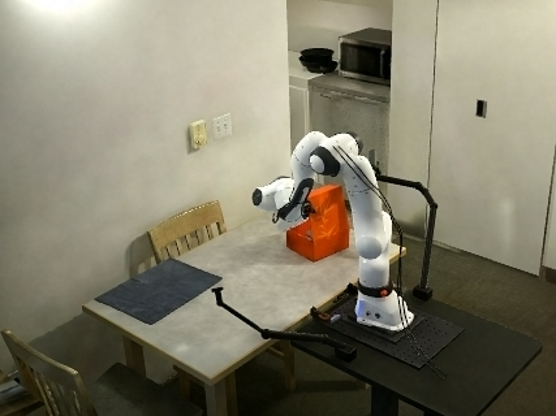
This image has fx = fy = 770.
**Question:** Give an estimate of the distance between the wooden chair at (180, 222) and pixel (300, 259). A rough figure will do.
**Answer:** 0.6 m

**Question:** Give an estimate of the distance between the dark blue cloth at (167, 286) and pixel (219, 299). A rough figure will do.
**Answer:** 0.8 m

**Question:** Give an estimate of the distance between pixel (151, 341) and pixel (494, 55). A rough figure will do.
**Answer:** 2.6 m

